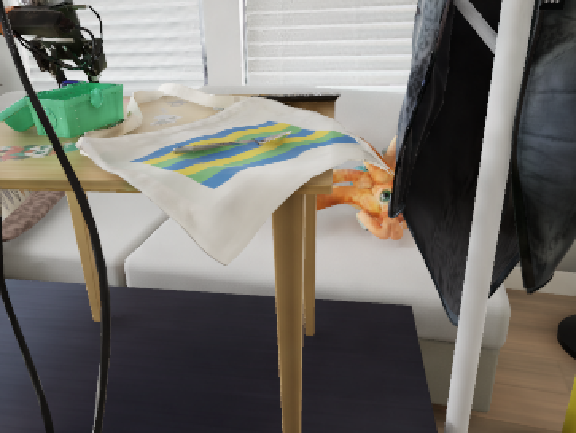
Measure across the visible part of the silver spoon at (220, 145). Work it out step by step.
Physical size ~ 14.4 cm
Edges: (175, 153), (286, 136)
Apparent size = sqrt((286 - 175)**2 + (153 - 136)**2) = 112 px
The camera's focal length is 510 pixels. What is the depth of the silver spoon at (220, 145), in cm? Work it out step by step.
Distance from the camera = focal length * physical size / apparent size = 510 * 14.4 / 112 = 65.6 cm
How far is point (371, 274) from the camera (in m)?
1.35
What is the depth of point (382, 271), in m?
1.36
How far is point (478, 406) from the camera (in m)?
1.34
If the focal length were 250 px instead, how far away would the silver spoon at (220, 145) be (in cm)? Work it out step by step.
Distance from the camera = focal length * physical size / apparent size = 250 * 14.4 / 112 = 32.1 cm
